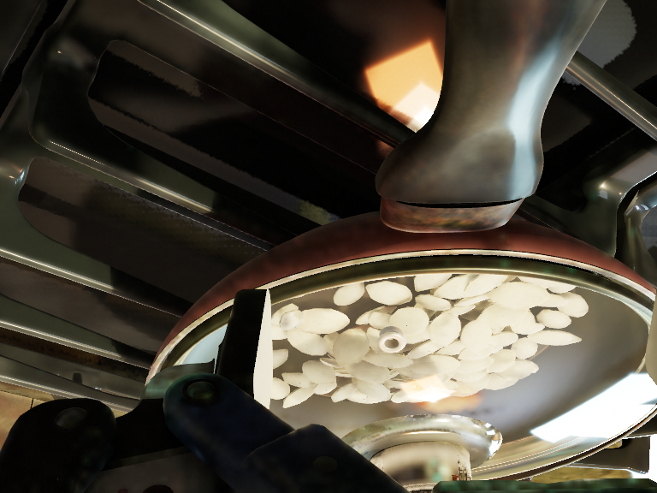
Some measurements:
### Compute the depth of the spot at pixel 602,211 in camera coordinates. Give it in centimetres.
I'd estimate 28.7 cm.

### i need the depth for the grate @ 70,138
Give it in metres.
Looks like 0.226 m.

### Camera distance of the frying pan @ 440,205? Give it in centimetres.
It's 19.4 cm away.

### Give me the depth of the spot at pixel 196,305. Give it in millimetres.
It's 236 mm away.

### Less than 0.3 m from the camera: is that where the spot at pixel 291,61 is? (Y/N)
Y

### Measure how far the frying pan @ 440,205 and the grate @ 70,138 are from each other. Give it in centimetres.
Somewhere around 11.5 cm.

